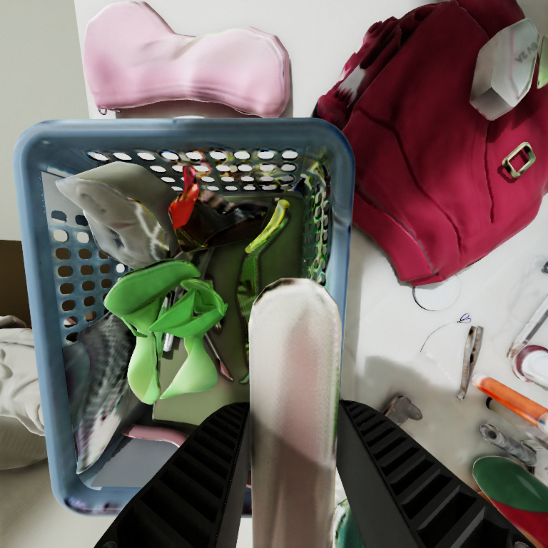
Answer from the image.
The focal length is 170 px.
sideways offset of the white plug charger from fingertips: Right 6.0 in
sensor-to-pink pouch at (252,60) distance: 5.9 in
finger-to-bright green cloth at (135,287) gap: 5.3 in
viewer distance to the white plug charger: 4.6 in
